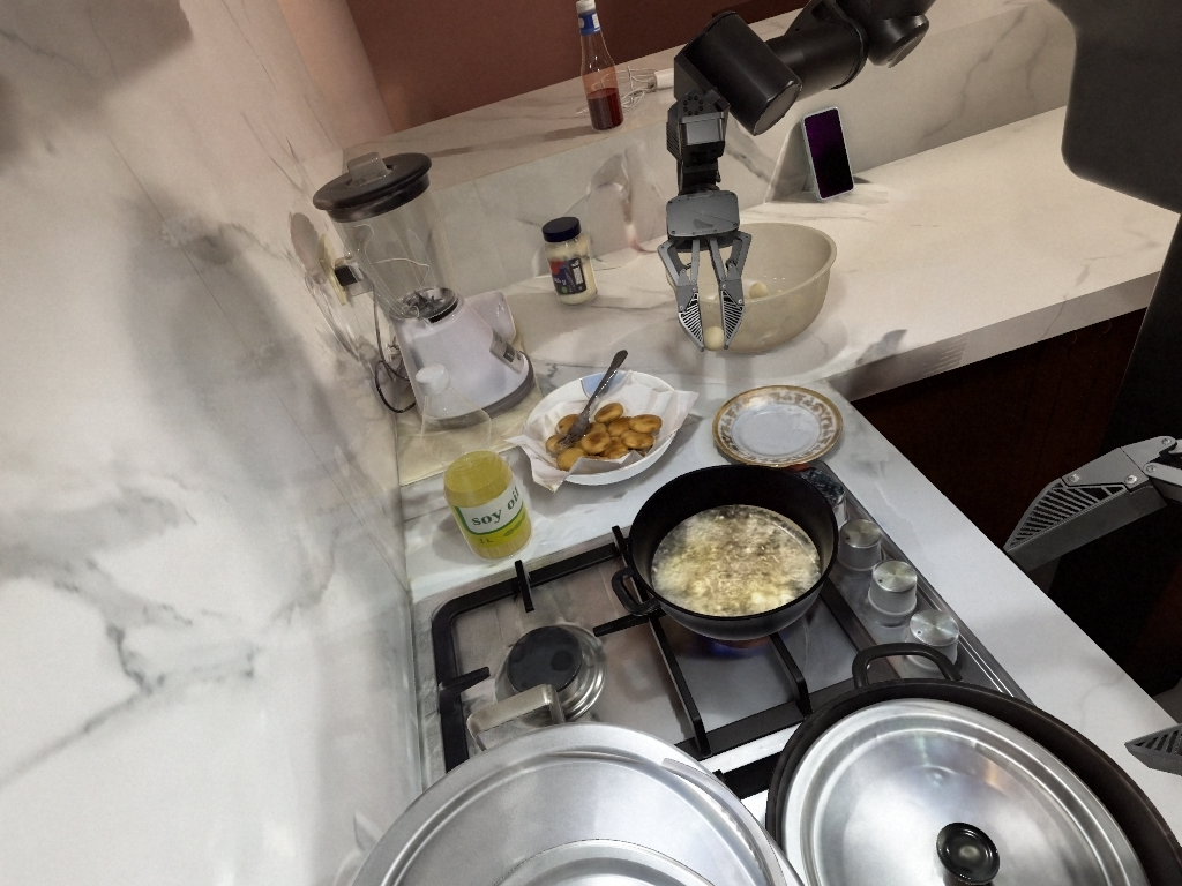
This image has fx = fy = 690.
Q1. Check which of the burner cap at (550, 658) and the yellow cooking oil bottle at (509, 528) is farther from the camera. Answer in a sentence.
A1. Of the burner cap at (550, 658) and the yellow cooking oil bottle at (509, 528), the camera is farther from the yellow cooking oil bottle.

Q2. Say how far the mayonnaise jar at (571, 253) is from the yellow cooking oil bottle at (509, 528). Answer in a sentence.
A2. The direct distance between the mayonnaise jar at (571, 253) and the yellow cooking oil bottle at (509, 528) works out to 572 millimeters.

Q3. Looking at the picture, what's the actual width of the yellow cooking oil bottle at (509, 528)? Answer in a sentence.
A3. The yellow cooking oil bottle at (509, 528) has a width of 73 millimeters.

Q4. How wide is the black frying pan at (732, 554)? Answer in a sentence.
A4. The black frying pan at (732, 554) has a width of 179 millimeters.

